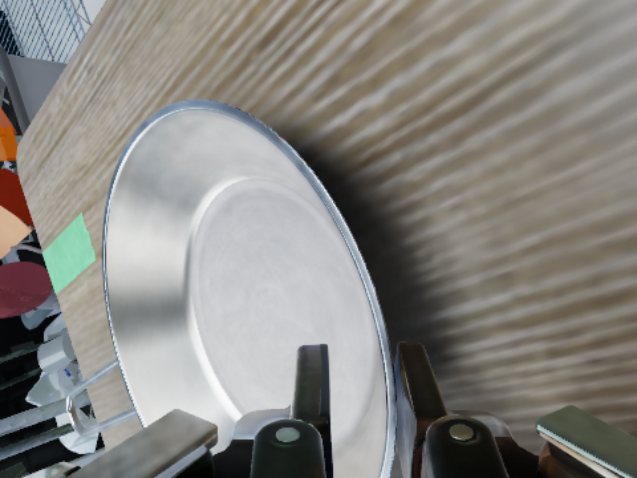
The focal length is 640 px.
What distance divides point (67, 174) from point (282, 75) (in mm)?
160

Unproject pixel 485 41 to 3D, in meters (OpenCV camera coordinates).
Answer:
(0.036, -0.042, 0.136)

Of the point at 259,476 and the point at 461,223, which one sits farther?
the point at 461,223

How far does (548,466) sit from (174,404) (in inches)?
6.24

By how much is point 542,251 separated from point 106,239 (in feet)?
0.504

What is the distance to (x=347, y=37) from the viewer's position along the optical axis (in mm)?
164

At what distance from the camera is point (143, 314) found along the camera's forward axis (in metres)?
0.236

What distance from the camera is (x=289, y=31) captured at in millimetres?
178

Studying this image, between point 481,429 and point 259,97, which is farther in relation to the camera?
point 259,97

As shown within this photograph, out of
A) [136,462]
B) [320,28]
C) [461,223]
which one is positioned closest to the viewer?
[136,462]

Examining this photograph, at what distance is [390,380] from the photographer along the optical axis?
0.140m

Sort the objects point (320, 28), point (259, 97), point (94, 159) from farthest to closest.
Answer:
point (94, 159)
point (259, 97)
point (320, 28)

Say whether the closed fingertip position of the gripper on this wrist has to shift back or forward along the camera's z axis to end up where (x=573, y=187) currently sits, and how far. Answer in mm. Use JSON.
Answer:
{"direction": "back", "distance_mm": 30}

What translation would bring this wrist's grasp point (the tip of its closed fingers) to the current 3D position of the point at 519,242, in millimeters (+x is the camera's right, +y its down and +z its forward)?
(34, -35, -19)

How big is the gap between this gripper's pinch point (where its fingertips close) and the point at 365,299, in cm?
2.4

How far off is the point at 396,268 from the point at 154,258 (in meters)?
0.103

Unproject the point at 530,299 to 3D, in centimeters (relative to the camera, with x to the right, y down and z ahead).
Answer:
(4.7, 1.3, 13.9)

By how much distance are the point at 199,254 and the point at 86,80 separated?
0.329 ft

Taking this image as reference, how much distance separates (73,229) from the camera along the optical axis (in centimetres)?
30.6

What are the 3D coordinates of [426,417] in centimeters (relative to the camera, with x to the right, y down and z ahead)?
(2.1, 3.4, 12.1)

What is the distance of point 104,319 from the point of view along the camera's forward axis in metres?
0.299

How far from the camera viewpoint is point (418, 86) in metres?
0.150

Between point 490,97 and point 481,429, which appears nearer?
point 481,429

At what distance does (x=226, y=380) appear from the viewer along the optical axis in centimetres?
23.0

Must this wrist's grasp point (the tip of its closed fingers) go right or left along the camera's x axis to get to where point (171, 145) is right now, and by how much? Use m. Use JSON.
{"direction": "left", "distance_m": 0.056}

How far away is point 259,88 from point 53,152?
159 mm

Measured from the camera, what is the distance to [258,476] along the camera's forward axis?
0.101 meters
